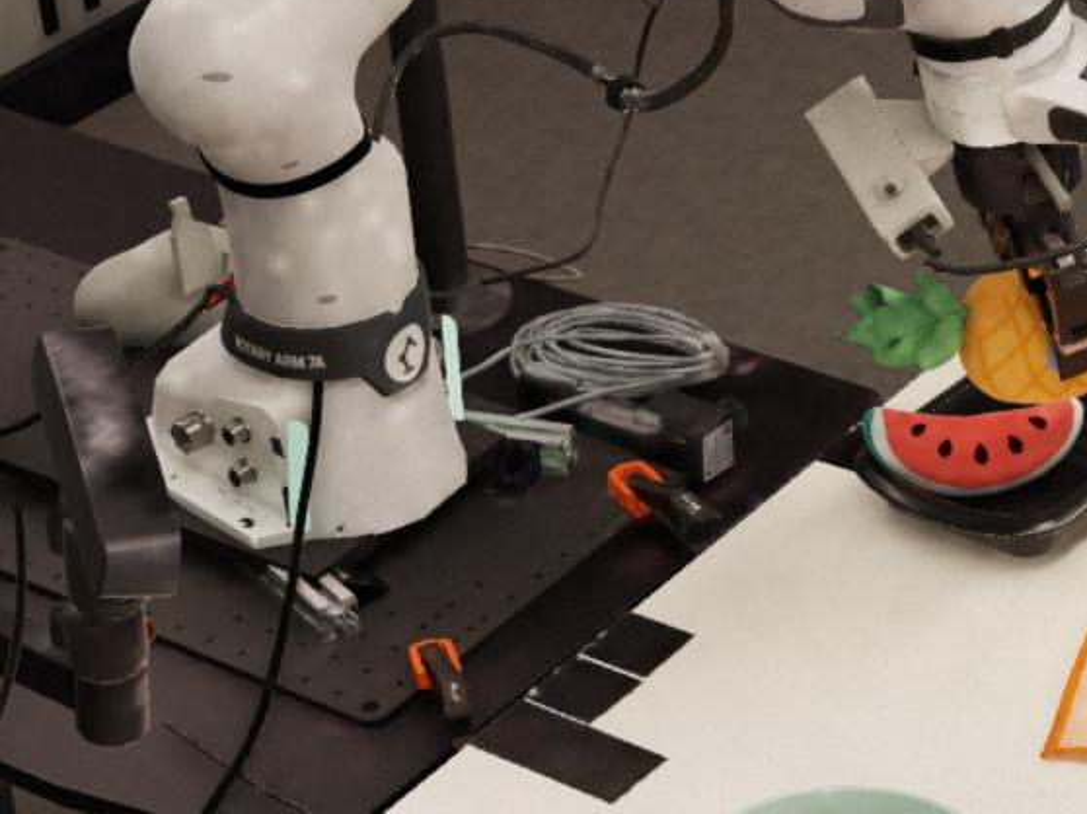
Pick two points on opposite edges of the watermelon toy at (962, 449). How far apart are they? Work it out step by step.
True size ≈ 12.2 cm
Endpoints: (872, 454), (1073, 444)
Size in pixels = √((1073 − 872)² + (454 − 444)²) = 201 px
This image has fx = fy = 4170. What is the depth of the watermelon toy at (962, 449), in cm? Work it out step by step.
Depth = focal length × true size ÷ size in pixels = 4170 × 12.2 ÷ 201 = 253.1 cm
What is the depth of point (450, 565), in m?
2.544
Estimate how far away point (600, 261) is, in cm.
437.2
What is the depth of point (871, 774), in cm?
227.4
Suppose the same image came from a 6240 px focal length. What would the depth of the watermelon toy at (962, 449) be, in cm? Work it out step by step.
Depth = focal length × true size ÷ size in pixels = 6240 × 12.2 ÷ 201 = 378.7 cm
